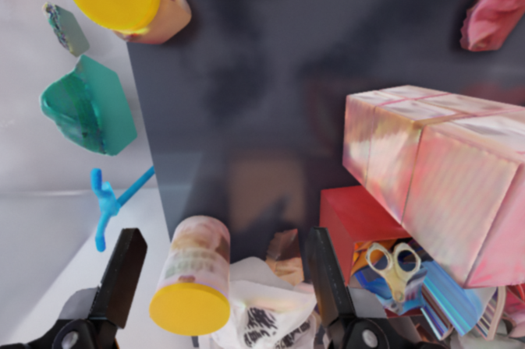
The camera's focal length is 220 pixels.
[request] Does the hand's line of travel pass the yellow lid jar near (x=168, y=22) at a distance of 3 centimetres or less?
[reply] No.
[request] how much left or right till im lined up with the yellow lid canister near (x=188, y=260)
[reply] About 5.6 centimetres left, I think.
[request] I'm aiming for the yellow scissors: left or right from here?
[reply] That's right.
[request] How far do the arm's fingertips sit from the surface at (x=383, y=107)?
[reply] About 20.1 centimetres.
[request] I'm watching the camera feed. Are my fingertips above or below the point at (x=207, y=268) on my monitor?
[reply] In the frame, the fingertips are above the point at (x=207, y=268).
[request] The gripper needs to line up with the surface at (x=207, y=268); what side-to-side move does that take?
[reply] 3.0 centimetres left, approximately.
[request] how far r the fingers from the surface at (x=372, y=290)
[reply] roughly 27.9 centimetres
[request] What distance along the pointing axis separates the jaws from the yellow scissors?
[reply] About 2.5 centimetres along the axis.
